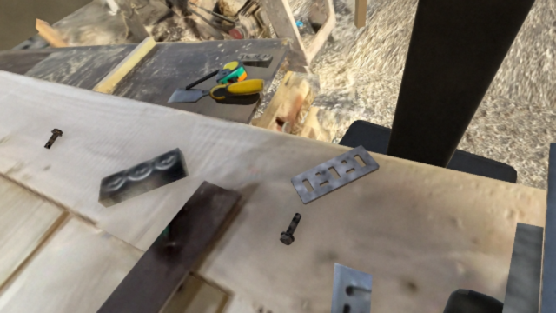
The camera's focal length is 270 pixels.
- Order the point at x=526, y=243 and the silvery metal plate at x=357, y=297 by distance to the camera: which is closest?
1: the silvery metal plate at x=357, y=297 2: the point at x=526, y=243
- 2: the point at x=526, y=243
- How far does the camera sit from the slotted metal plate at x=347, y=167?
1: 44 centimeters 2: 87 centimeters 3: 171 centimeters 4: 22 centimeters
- 4: 22 centimeters
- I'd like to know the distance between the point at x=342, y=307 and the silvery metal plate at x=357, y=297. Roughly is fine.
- 1 centimeter.
